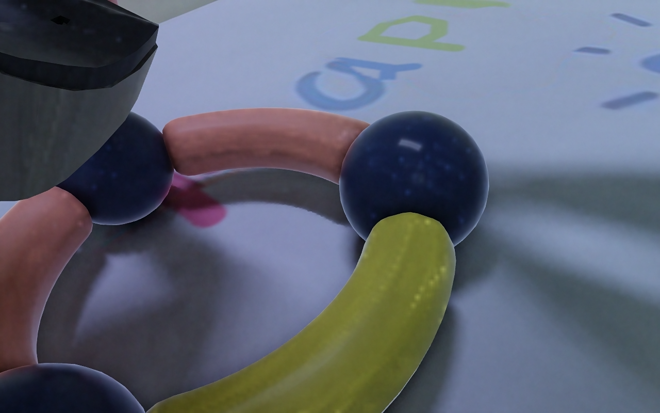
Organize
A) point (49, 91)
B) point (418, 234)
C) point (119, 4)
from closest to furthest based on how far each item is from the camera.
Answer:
point (49, 91) < point (418, 234) < point (119, 4)

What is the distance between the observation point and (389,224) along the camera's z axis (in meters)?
0.09

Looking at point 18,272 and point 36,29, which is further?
point 18,272

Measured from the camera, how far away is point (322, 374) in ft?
0.21

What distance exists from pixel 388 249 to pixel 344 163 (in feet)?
0.10

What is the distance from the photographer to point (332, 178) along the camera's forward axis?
123 millimetres

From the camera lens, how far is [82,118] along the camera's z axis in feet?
0.19

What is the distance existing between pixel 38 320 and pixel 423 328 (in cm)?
8.5

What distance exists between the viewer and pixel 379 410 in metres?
0.07

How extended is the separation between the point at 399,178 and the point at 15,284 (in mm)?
86

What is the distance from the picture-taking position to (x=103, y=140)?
65 mm

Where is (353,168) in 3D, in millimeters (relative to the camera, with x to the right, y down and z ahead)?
(5, -9, 100)

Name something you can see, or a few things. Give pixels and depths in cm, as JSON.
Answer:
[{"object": "pink curved stick", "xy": [262, 146], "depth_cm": 13.0}]

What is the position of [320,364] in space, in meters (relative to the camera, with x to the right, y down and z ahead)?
(-0.001, 0.023, 0.066)

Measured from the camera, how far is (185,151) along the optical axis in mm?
132

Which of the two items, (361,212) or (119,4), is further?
(119,4)

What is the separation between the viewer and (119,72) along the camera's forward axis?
0.06 meters

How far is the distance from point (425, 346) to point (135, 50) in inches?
2.52
